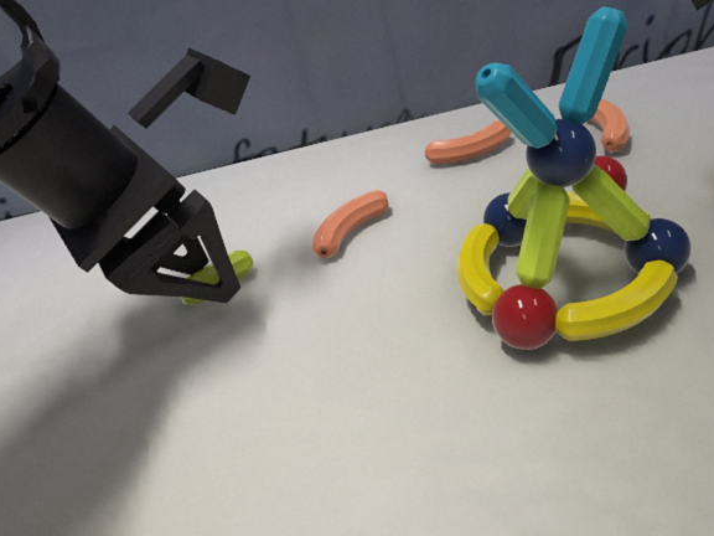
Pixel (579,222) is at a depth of 38.9 cm.
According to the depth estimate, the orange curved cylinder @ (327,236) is 42.9 cm from the camera.
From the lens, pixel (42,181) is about 31.5 cm away.
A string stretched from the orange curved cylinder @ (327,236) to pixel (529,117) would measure 18.5 cm.
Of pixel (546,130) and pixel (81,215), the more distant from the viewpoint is pixel (81,215).
